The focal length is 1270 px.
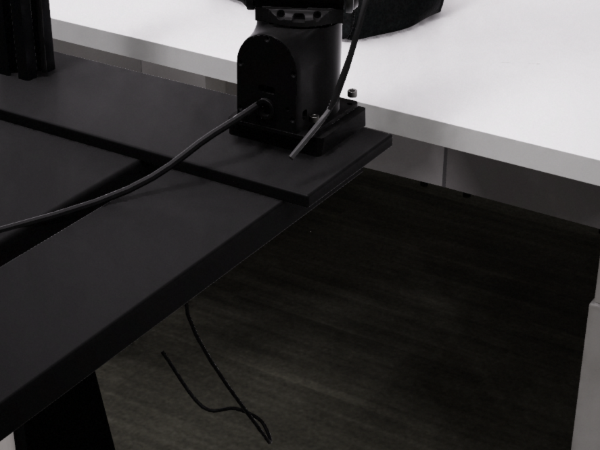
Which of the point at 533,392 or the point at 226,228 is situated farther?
the point at 533,392

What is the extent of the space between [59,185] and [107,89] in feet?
0.60

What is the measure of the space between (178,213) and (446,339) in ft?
4.18

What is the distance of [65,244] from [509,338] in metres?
1.38

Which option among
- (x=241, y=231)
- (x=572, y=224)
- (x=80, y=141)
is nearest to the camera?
(x=241, y=231)

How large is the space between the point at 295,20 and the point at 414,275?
1.40 meters

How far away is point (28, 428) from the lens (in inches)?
57.69

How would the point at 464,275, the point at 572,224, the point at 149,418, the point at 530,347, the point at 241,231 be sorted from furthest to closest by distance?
1. the point at 572,224
2. the point at 464,275
3. the point at 530,347
4. the point at 149,418
5. the point at 241,231

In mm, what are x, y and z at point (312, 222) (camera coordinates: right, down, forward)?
(25, -6, 2598)

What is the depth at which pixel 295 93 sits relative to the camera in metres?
1.04

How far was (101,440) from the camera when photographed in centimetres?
138.7

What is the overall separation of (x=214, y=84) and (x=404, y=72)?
1153mm

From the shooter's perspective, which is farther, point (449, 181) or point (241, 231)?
point (449, 181)

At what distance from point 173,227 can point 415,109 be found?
321mm

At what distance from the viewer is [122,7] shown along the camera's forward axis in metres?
1.47

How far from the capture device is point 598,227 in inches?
100.40

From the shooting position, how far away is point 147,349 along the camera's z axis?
2.19m

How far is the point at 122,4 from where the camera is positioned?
1.49 metres

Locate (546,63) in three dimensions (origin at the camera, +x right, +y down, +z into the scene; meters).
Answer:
(0.254, -0.167, 1.317)

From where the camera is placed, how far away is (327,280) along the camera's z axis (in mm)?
2392

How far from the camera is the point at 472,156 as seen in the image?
2.65m

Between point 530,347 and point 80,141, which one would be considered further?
point 530,347

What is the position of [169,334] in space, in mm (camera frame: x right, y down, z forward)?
(-228, 191, 2227)
